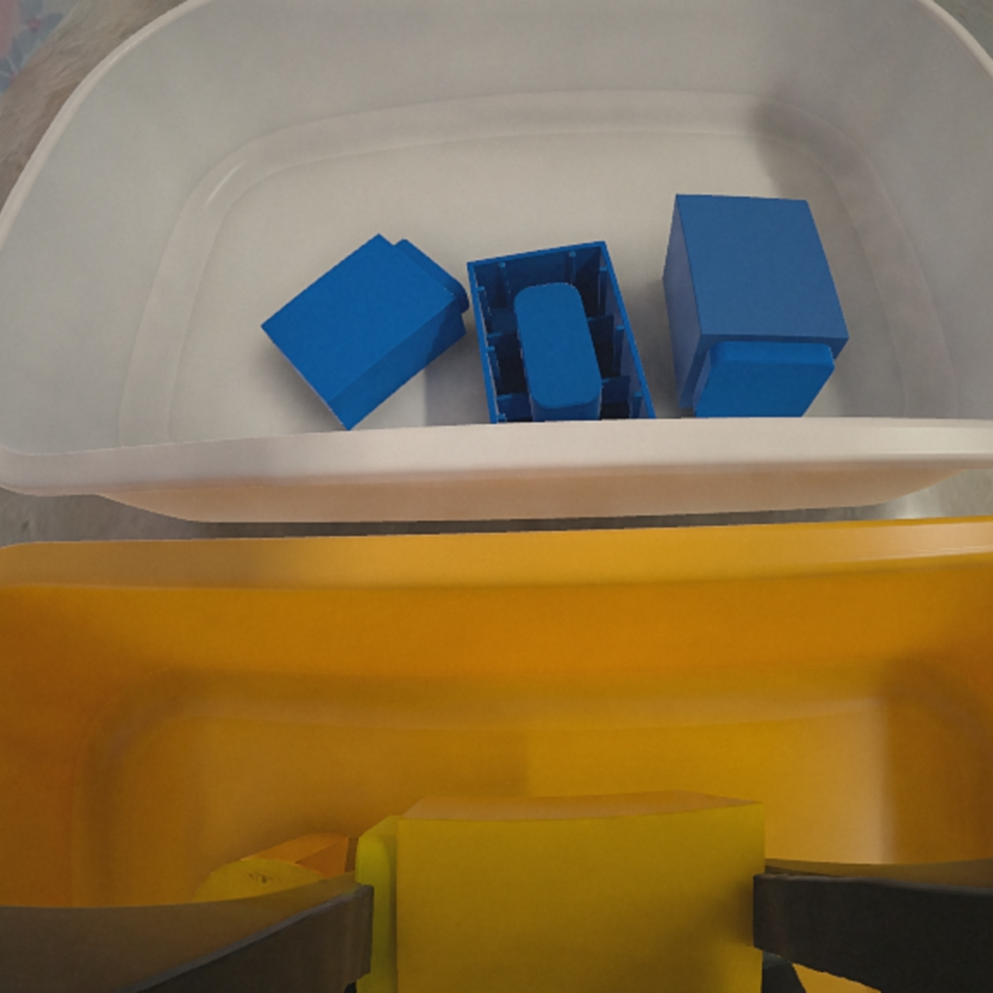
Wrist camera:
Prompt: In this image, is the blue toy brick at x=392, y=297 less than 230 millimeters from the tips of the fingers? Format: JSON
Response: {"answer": true}

